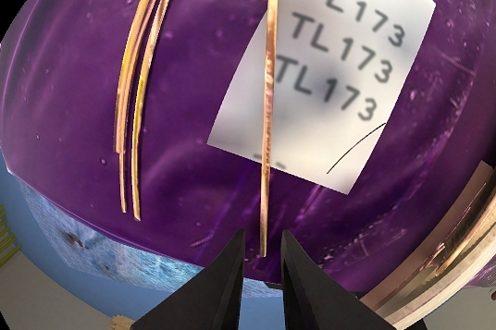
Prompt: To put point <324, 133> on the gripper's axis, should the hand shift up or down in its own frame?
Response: Move the gripper up.

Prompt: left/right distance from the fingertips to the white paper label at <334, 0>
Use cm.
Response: From here, 3.0cm right.

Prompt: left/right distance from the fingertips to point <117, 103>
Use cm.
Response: From here, 7.0cm left.

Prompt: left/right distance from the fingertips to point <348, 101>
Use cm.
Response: From here, 3.8cm right.

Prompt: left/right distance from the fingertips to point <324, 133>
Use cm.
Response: From here, 2.8cm right.

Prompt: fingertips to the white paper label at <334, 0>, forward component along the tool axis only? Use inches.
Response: That'd be 0.4in.

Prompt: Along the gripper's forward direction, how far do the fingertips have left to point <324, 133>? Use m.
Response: Roughly 0.009m.

